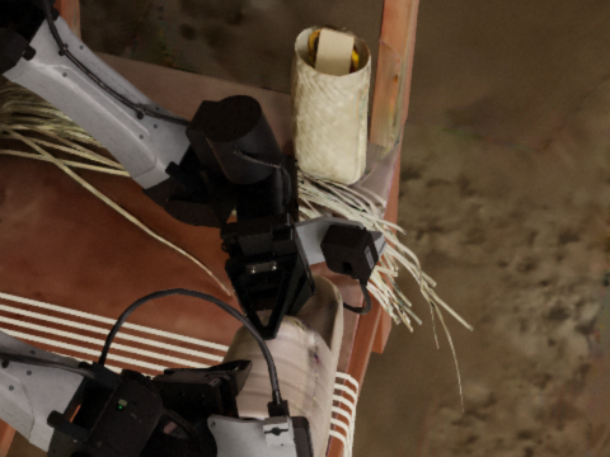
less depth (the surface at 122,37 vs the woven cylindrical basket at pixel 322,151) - the woven cylindrical basket at pixel 322,151
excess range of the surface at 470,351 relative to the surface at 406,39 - 1.6 ft
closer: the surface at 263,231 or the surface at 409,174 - the surface at 263,231
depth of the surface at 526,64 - 10.0 ft
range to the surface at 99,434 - 5.8 ft
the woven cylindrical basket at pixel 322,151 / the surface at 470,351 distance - 1.8 ft
